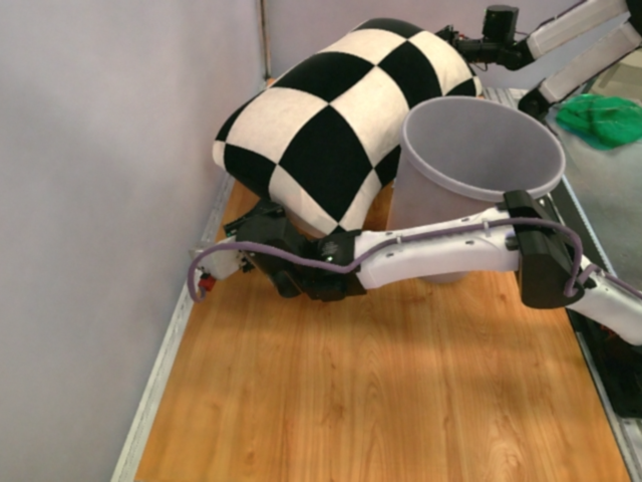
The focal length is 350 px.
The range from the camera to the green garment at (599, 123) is 100 centimeters.
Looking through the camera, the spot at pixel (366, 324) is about 64 centimeters away.
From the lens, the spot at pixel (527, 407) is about 57 centimeters away.
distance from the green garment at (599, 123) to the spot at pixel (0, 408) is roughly 136 centimeters
